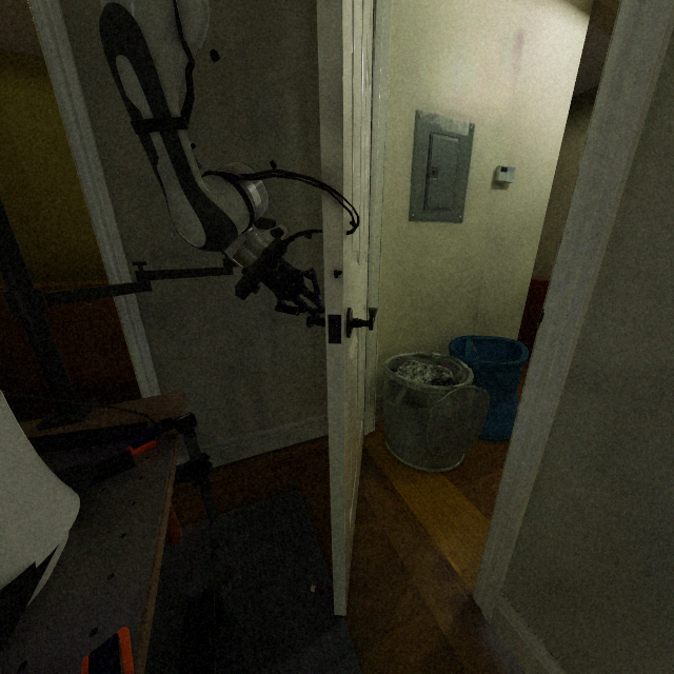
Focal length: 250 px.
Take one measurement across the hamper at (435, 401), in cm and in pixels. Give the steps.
True size: about 64.8 cm
Edges: (435, 353), (435, 471)
Apparent size = 471 - 353 = 118 px
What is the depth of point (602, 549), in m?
0.478
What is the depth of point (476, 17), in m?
1.174
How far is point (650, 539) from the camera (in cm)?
41.7
